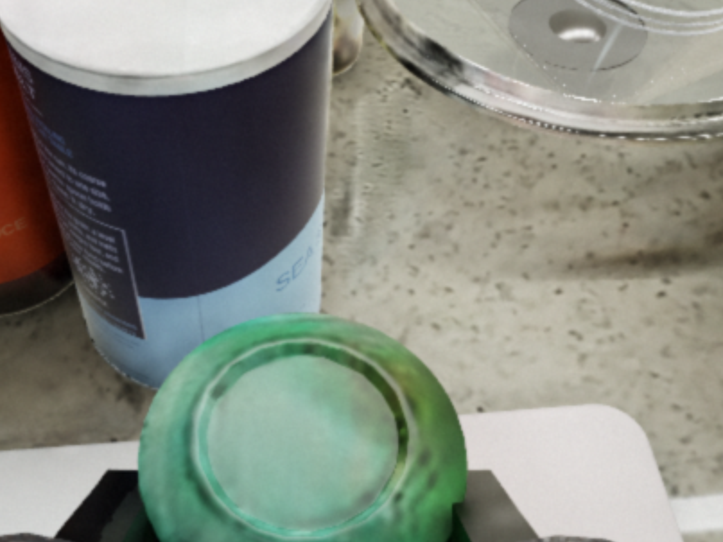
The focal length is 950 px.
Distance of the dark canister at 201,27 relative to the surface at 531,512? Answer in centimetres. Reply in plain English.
Around 17.2 cm.

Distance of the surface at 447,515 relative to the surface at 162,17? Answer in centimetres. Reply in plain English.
Around 15.1 cm.

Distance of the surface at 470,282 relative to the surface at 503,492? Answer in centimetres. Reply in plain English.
Around 23.7 cm.

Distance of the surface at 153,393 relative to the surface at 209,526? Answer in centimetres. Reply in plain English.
Around 21.7 cm.

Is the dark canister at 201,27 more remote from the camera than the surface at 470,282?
No.

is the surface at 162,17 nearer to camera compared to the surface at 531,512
Yes.

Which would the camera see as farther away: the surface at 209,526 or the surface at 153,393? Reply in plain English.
I'd go with the surface at 153,393.

